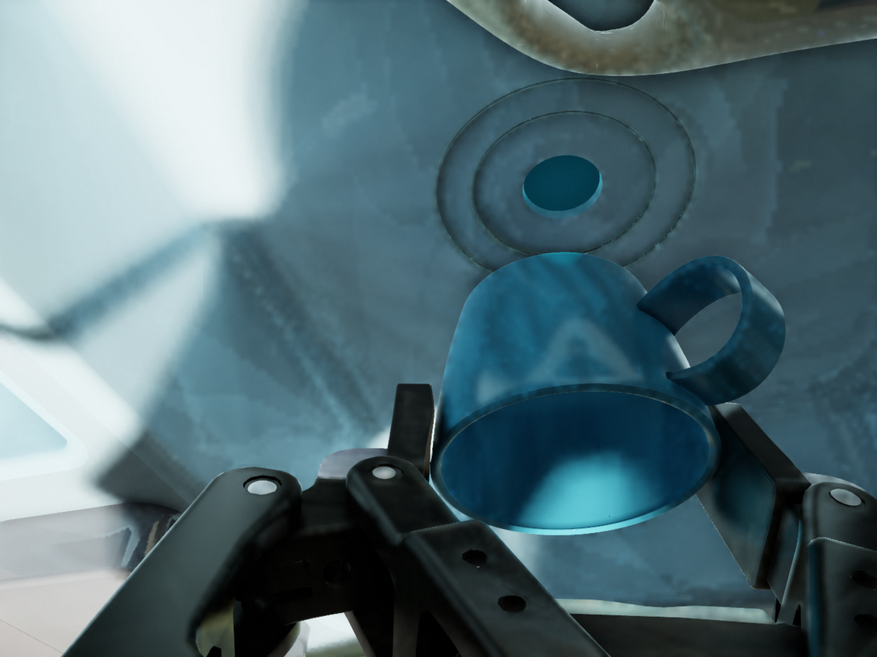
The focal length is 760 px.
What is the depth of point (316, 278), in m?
0.195
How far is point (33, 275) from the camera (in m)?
0.124
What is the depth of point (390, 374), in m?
0.224
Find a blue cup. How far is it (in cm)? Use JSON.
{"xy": [587, 454], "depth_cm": 18.5}
